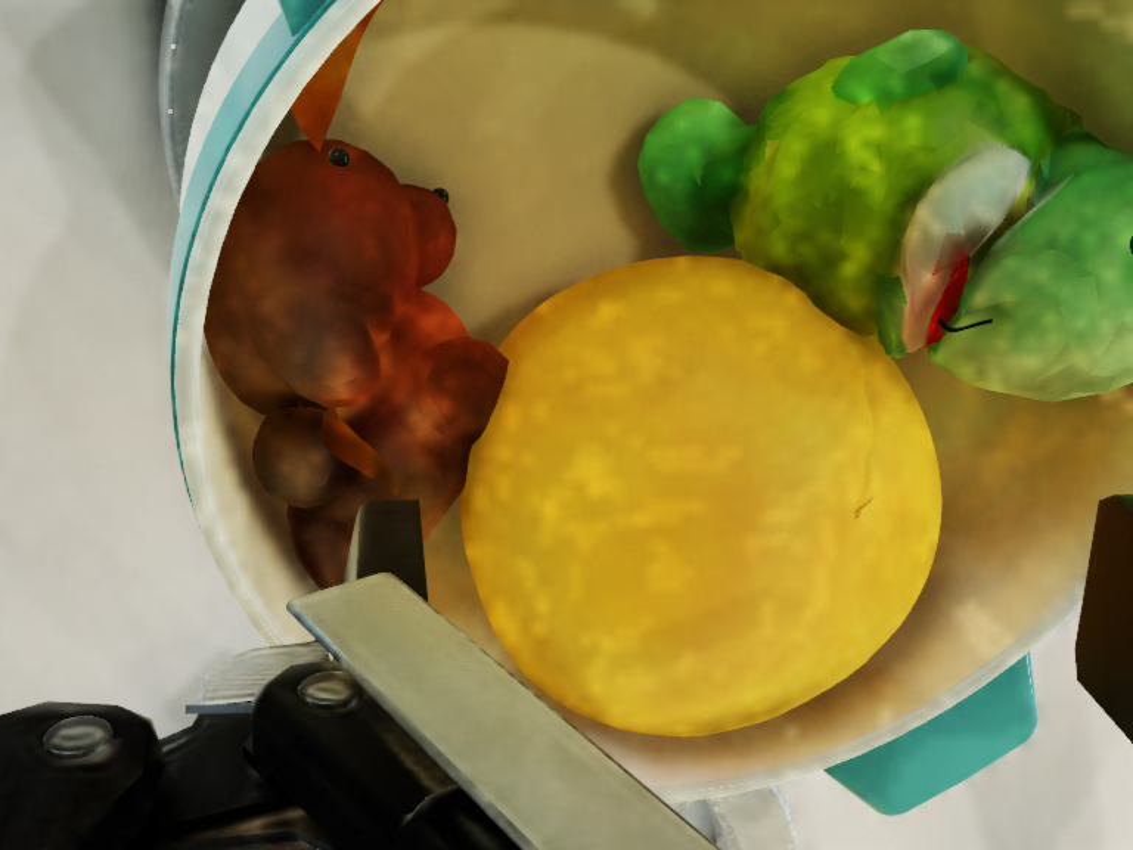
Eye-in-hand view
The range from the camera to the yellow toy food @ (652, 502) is 18 cm.
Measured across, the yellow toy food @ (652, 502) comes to 6 cm.
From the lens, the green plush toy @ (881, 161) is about 19 cm away.
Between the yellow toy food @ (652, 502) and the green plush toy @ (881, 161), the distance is 5 cm.
